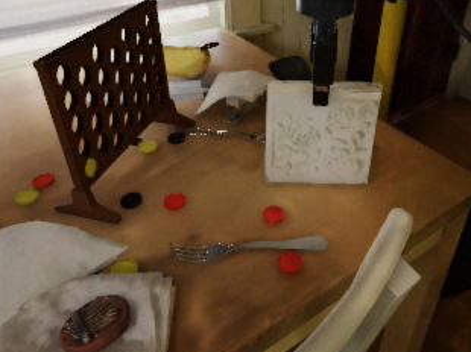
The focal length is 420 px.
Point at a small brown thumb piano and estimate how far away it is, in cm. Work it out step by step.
Position in the image: (75, 340)
Opposite edges: (83, 306), (107, 346)
Apparent span = √((107 - 83)² + (346 - 306)²) = 47 px
Physical span ≈ 5.1 cm
Depth = focal length × physical span / apparent span = 420 × 5.1 / 47 = 45.6 cm
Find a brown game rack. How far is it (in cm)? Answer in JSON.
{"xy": [73, 56], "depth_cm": 52.1}
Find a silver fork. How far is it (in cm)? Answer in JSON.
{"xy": [309, 243], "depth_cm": 56.4}
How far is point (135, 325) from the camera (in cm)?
44.8
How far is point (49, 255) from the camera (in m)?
0.53
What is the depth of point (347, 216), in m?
0.61
